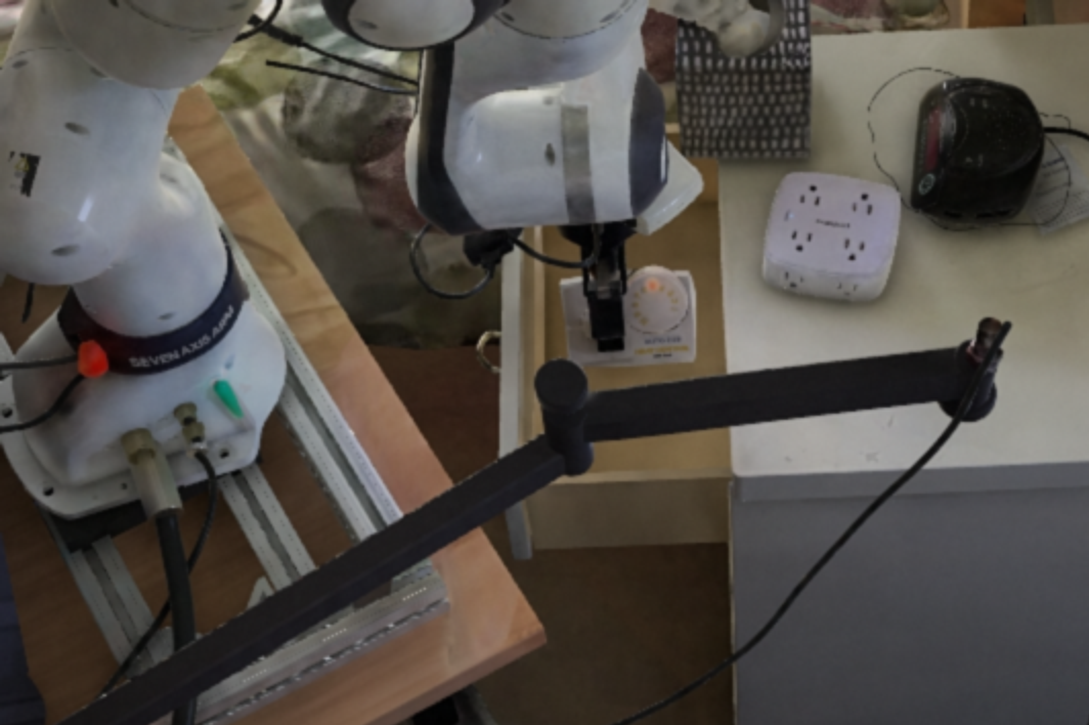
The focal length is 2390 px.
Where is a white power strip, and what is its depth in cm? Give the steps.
Pixel: (834, 250)
Endpoints: (767, 225), (894, 246)
Span in the image = √((894 - 767)² + (246 - 225)²) = 129 px
Actual span ≈ 10.8 cm
Distance = focal length × actual span / span in the image = 2390 × 10.8 / 129 = 200.1 cm
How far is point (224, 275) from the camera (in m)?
1.71
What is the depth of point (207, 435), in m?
1.79
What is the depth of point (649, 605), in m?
2.66
